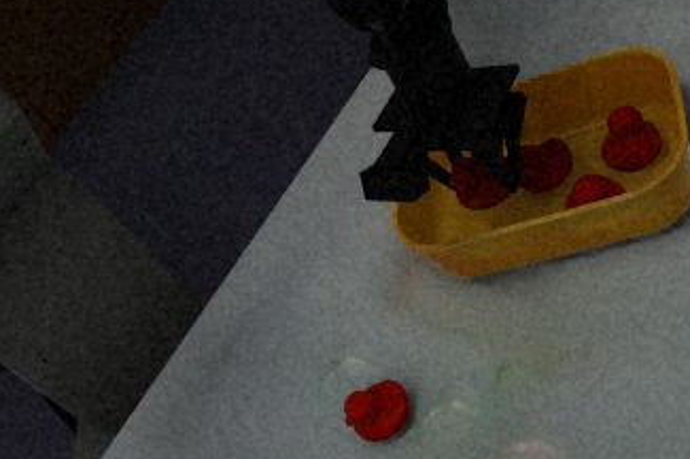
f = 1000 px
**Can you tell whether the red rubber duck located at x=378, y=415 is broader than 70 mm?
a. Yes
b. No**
b. No

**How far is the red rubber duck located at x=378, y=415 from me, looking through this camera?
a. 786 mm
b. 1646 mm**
a. 786 mm

